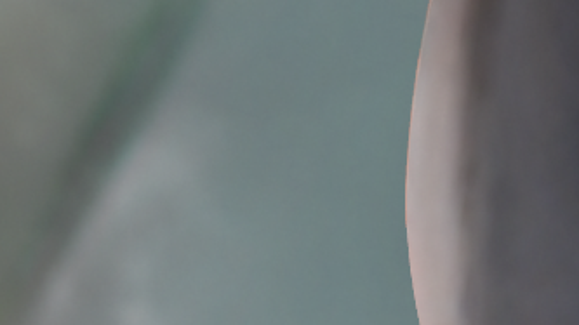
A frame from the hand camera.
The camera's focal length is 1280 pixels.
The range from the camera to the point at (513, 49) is 13.7 cm.
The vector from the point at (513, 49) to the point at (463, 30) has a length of 0.6 cm.
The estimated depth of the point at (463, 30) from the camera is 13.8 cm.
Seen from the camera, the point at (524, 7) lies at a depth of 13.6 cm.
